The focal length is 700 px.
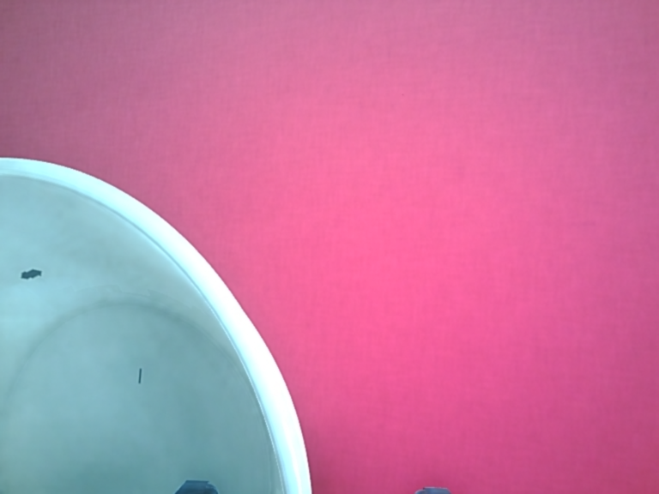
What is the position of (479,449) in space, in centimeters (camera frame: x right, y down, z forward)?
(3.0, 4.1, 14.1)

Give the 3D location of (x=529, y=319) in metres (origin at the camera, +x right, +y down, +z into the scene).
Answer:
(0.040, 0.014, 0.139)

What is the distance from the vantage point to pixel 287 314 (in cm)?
15.8

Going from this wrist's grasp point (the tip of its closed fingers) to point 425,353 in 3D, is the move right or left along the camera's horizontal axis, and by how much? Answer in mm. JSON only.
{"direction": "right", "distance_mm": 23}

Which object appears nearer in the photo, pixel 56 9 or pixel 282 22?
pixel 282 22

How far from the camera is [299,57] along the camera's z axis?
0.525ft

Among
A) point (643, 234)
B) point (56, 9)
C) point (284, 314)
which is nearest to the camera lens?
point (643, 234)

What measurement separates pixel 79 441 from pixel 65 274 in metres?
0.04

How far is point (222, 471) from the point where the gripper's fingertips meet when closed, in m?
0.04

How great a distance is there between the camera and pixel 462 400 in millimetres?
143

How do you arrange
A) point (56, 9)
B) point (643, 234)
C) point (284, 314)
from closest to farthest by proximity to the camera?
1. point (643, 234)
2. point (284, 314)
3. point (56, 9)

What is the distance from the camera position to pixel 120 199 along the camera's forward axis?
4.46 inches

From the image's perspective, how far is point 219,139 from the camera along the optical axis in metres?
0.17

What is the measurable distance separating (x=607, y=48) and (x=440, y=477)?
0.303 feet

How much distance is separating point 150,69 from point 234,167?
3.6 centimetres

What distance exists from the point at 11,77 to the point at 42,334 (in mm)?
73

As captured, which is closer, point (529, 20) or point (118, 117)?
point (529, 20)

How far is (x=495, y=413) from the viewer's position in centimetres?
14.0

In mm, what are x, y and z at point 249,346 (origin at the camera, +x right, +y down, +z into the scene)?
(-12, 15, 104)

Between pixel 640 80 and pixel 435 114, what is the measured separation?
40 millimetres

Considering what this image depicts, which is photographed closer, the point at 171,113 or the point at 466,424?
the point at 466,424

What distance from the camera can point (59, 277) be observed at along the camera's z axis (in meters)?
0.16

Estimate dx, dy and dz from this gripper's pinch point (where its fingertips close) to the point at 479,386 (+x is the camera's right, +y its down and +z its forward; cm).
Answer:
(3.3, -2.1, 2.4)

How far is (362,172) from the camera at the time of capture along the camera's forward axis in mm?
153

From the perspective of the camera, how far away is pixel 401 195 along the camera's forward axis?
0.492ft

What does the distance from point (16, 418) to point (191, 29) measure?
10.6 cm
